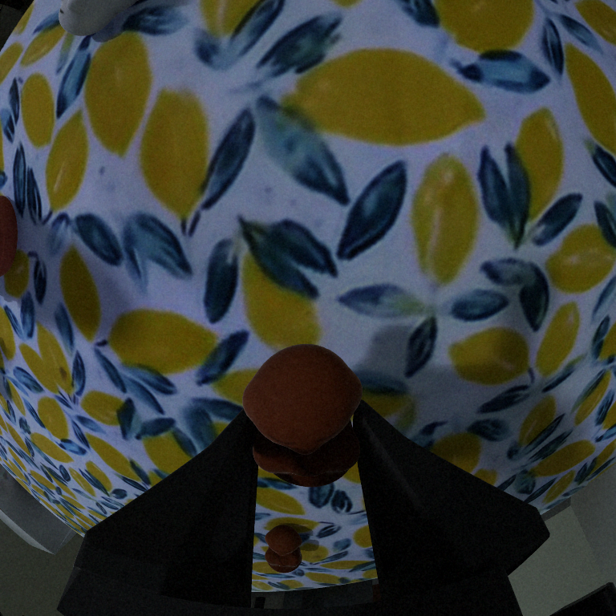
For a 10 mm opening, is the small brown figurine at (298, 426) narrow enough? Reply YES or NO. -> NO.
